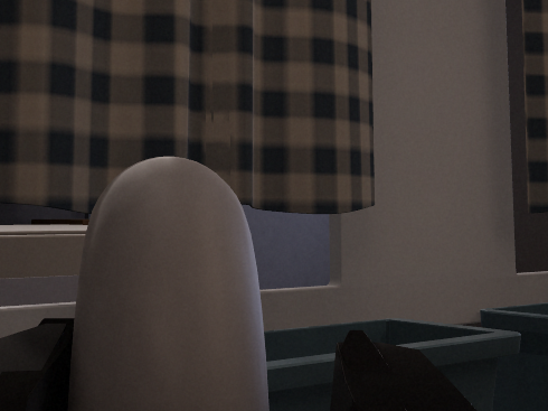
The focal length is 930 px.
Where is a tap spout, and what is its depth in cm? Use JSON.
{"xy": [161, 218], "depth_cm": 13.1}
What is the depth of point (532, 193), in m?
0.382
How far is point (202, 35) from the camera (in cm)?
28.6
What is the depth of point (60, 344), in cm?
12.7
